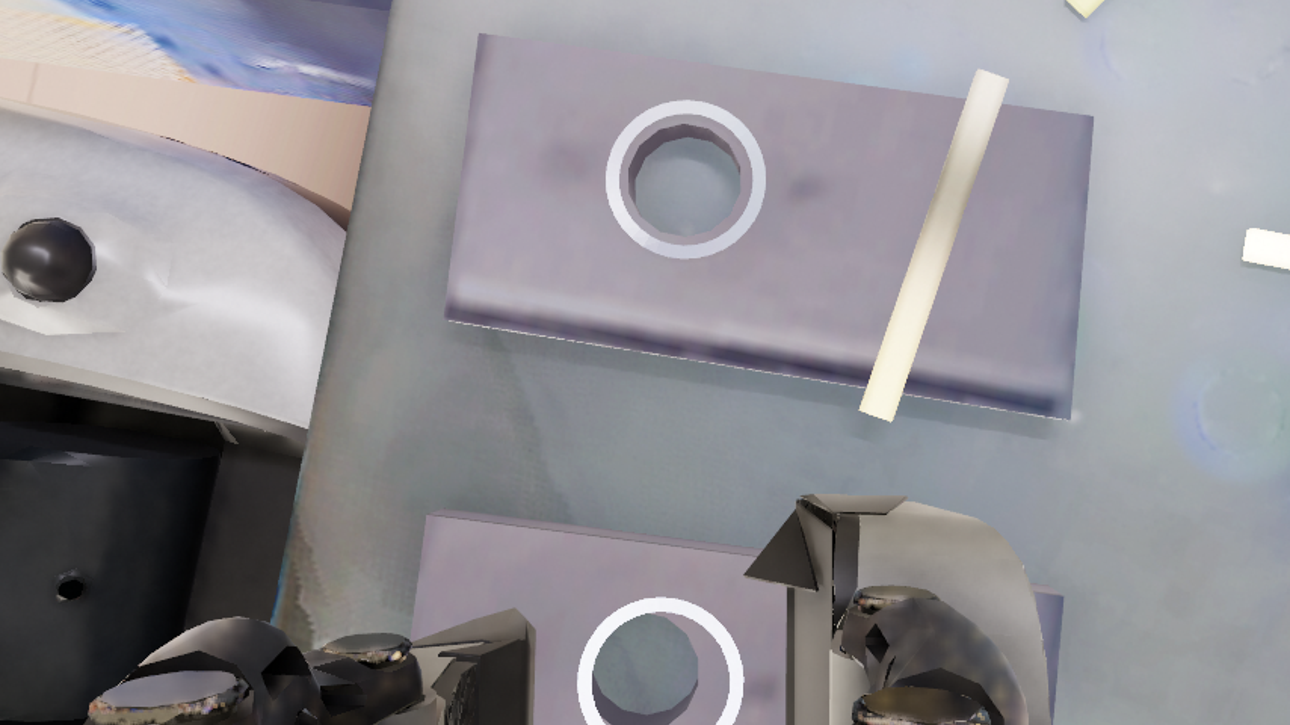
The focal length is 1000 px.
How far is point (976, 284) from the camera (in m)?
0.16
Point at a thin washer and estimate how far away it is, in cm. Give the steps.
Position in the image: (651, 242)
Endpoints: (606, 178), (765, 178)
Size in the image = 765 − 606 = 159 px
Actual size ≈ 2.6 cm
Depth = focal length × actual size / size in the image = 1000 × 2.6 / 159 = 16.4 cm
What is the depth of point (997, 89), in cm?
16.4
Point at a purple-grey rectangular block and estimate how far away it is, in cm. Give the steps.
Position in the image: (521, 225)
Endpoints: (461, 181), (916, 243)
Size in the image = √((916 − 461)² + (243 − 181)²) = 459 px
Actual size ≈ 7.6 cm
Depth = focal length × actual size / size in the image = 1000 × 7.6 / 459 = 16.6 cm
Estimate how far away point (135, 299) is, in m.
0.57
